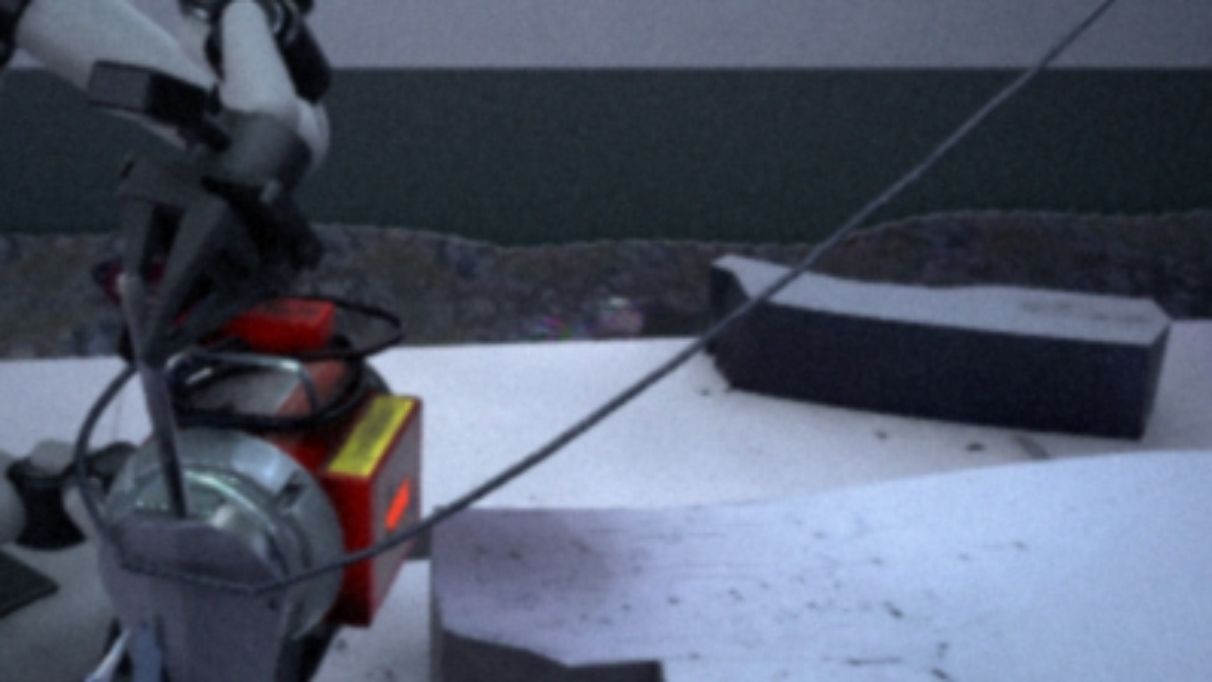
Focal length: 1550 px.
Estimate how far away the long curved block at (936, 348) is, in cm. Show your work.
Physical span: about 19.1 cm
Edges: (930, 419), (942, 289)
Apparent span = sqrt((942 - 930)^2 + (419 - 289)^2) = 131 px
Distance from the camera = focal length * physical span / apparent span = 1550 * 19.1 / 131 = 226.0 cm
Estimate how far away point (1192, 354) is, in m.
2.39
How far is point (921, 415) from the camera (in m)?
2.13
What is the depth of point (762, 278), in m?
2.22
